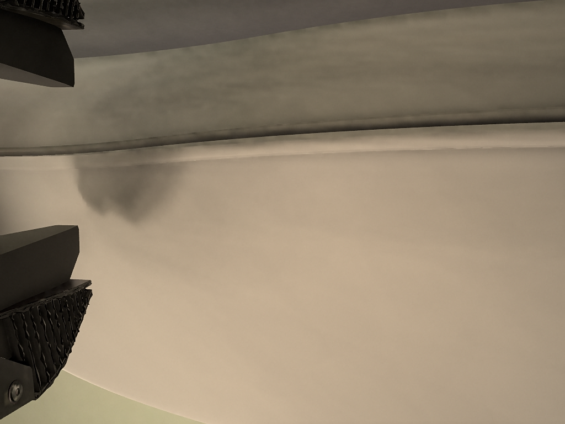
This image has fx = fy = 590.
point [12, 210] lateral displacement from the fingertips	Left: 3.7 cm
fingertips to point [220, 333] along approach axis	1.3 cm
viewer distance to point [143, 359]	25.3 cm
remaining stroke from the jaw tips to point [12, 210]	2.5 cm
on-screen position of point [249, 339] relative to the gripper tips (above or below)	Below
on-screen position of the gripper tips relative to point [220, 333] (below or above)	Above
